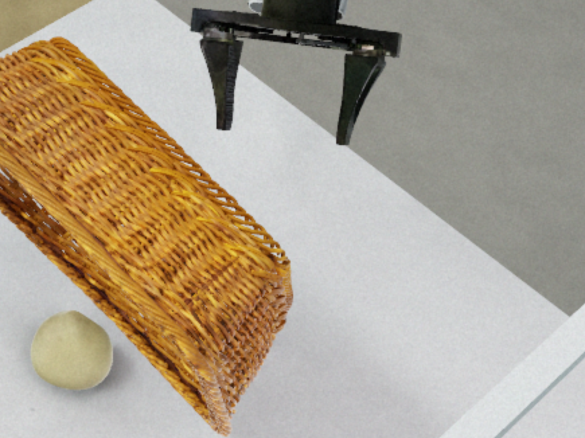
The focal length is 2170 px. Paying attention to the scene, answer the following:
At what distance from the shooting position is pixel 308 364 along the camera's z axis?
66.06 inches

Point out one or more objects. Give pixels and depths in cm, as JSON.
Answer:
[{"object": "pale yellow lumpy food", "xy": [59, 344], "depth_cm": 157.5}, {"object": "brown wicker basket", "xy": [101, 188], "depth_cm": 140.3}]

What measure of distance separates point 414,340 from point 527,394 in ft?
2.175

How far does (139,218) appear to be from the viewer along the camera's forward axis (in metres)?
1.396

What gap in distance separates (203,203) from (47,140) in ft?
0.359

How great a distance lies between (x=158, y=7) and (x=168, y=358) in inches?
19.03

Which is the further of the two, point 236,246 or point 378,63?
point 378,63

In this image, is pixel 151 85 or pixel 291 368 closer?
pixel 291 368

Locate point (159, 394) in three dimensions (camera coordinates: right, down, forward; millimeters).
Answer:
(-99, 130, 1614)

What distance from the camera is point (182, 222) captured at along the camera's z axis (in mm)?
1398

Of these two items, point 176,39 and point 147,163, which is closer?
point 147,163

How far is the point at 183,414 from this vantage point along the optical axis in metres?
1.607

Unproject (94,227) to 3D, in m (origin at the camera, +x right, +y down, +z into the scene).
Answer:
(-0.126, 0.006, 1.384)

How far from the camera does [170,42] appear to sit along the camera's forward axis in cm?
189.4

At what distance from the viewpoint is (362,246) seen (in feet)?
5.860

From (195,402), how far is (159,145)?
0.201 metres

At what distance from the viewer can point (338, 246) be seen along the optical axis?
1.778m

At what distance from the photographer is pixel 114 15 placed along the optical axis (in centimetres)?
189.8
